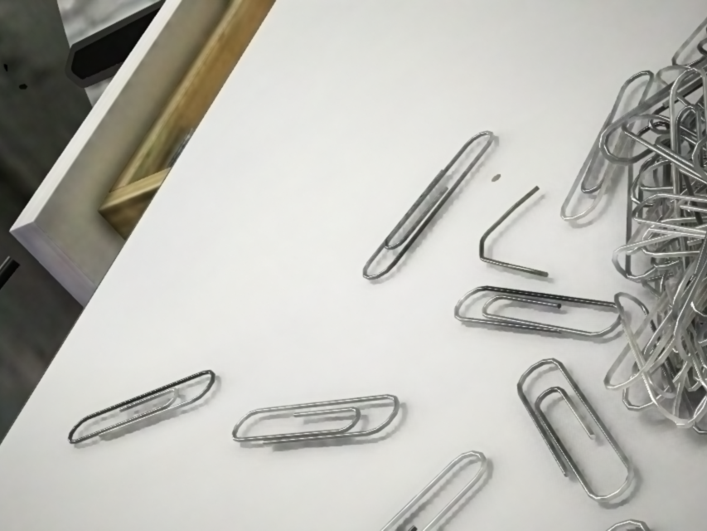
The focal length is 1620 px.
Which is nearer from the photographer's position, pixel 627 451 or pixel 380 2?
pixel 627 451

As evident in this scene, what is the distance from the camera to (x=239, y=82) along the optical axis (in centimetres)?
51.8

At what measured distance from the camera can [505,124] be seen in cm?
38.0

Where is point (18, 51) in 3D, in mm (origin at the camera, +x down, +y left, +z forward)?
(-285, 445, 2155)

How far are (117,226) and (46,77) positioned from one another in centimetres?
147.4

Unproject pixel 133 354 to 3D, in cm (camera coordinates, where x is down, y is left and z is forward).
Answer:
(2.3, 5.6, 41.3)

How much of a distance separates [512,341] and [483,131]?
84 mm

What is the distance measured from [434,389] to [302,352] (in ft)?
0.170

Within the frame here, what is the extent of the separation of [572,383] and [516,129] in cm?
10.5

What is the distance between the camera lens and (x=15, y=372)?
201.7 cm

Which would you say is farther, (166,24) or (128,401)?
(166,24)

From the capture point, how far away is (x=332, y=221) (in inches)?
15.69

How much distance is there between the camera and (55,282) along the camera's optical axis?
2103 millimetres

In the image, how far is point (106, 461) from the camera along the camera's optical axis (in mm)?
378

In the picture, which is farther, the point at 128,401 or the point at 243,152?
the point at 243,152

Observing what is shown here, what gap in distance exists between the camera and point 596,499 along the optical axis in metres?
0.258

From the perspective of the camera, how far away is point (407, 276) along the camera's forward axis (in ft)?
1.163
